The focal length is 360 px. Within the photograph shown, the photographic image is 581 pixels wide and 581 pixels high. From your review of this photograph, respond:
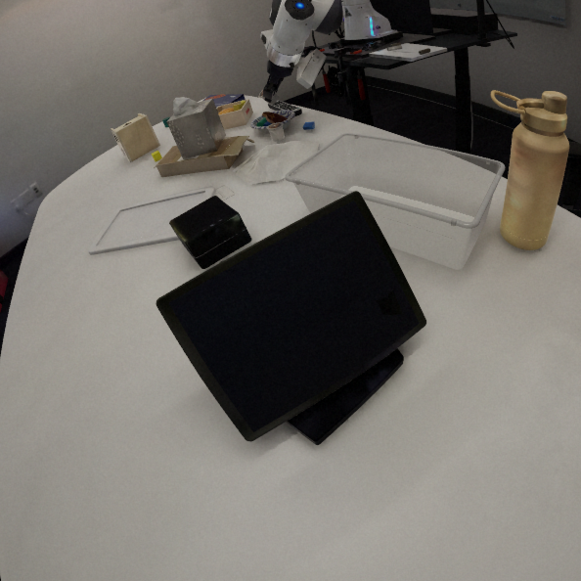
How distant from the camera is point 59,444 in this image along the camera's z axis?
460mm

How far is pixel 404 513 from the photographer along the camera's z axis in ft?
1.039

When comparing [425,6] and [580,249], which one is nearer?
[580,249]

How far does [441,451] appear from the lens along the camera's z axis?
352 millimetres

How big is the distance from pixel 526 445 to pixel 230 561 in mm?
359

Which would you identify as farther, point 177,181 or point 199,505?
point 177,181

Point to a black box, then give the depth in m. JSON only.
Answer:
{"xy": [200, 229], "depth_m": 0.635}

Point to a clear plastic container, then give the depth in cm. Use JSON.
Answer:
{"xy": [447, 208], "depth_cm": 62.0}

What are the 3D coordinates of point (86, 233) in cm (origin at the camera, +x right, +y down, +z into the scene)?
(-59.9, -16.6, 92.3)

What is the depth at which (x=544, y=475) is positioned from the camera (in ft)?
0.956

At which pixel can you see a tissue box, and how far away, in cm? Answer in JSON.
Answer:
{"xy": [195, 135], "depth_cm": 90.3}

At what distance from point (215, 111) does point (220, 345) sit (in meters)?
0.824

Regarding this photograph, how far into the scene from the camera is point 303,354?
1.247 feet

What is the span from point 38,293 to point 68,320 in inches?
8.65

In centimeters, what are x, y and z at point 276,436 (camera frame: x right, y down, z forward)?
(-1.7, 18.0, 41.4)

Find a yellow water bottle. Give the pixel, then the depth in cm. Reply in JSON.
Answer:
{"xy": [529, 166], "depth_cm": 40.7}

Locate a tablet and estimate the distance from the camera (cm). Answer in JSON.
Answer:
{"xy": [287, 298], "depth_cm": 37.4}

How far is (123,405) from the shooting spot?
1.614 ft

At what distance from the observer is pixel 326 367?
38.7 cm

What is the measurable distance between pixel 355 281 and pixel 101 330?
19.71 inches

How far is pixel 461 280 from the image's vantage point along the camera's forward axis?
506mm

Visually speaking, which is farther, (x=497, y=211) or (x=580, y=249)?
(x=497, y=211)

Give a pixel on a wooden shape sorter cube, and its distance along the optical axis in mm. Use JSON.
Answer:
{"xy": [142, 131], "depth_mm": 1204}
